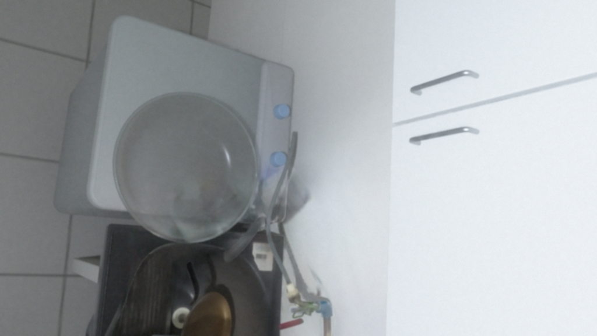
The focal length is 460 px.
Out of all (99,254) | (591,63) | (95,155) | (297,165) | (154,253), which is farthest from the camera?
(99,254)

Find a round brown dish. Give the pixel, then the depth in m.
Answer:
(217,310), 1.415 m

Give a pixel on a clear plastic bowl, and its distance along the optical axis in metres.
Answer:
[185,150], 1.343 metres

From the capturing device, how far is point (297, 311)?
1.188 m

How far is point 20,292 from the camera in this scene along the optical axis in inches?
69.98

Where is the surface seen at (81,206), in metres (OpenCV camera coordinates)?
(-0.681, 0.122, 1.430)

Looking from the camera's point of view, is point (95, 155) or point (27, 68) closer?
point (95, 155)

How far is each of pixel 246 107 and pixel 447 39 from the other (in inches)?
34.87

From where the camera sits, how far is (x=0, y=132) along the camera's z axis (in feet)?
5.893

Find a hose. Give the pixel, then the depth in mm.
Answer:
(269, 231), 1260 mm

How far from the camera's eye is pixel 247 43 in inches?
76.84

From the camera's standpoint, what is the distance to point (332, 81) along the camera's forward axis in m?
1.402

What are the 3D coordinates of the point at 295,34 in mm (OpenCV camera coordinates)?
(-9, -476, 1628)

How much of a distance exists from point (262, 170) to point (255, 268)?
0.308 m

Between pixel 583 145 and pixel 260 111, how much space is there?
3.563ft

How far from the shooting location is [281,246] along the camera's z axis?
4.821ft

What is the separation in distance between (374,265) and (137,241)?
24.86 inches

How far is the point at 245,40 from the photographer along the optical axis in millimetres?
1971

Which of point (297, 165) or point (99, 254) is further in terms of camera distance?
point (99, 254)

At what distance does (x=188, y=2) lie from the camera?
91.24 inches
